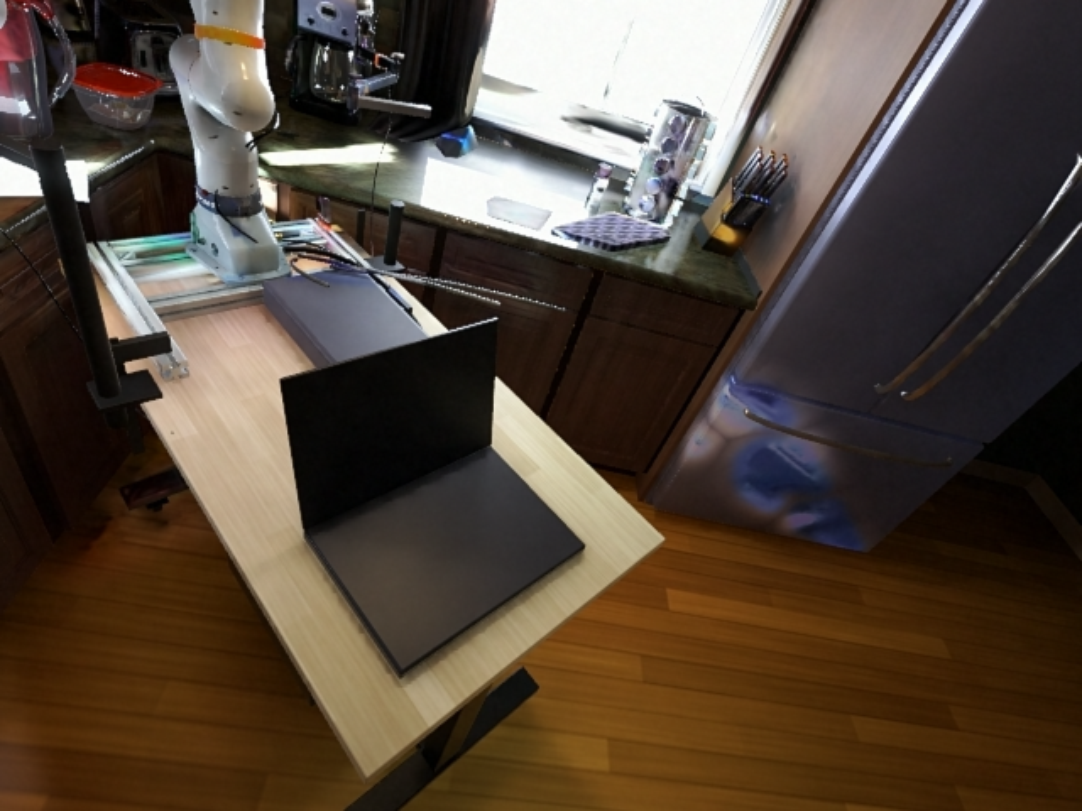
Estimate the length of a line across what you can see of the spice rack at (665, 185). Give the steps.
True span: about 18.4 cm
Edge pixels: (642, 147), (697, 168)
Apparent span = sqrt((697 - 642)^2 + (168 - 147)^2) = 59 px
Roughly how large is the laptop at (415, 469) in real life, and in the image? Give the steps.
True span: about 40.8 cm
Edge pixels: (371, 353), (476, 624)
Apparent span = sqrt((476 - 371)^2 + (624 - 353)^2) = 291 px
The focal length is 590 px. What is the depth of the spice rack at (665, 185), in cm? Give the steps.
Depth = focal length * true span / apparent span = 590 * 18.4 / 59 = 184.0 cm
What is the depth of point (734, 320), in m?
1.779
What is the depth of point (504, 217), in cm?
161.9
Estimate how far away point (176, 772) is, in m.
1.279
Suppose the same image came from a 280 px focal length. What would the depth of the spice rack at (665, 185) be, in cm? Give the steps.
Depth = focal length * true span / apparent span = 280 * 18.4 / 59 = 87.3 cm
